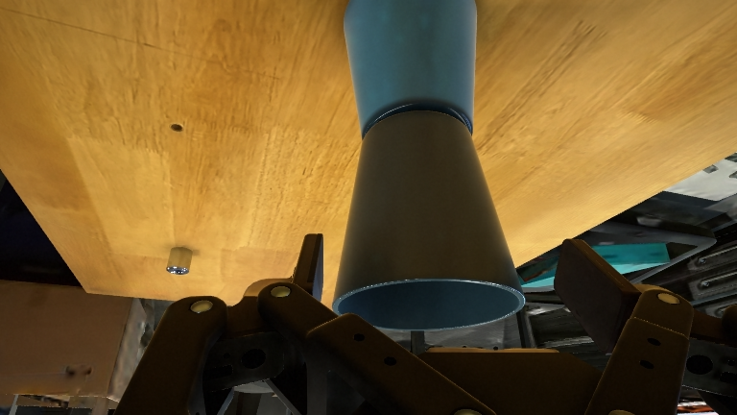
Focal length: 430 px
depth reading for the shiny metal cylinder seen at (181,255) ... 21 in
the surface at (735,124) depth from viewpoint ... 13 in
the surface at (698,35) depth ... 10 in
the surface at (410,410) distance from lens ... 3 in
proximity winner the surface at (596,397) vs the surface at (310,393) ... the surface at (596,397)
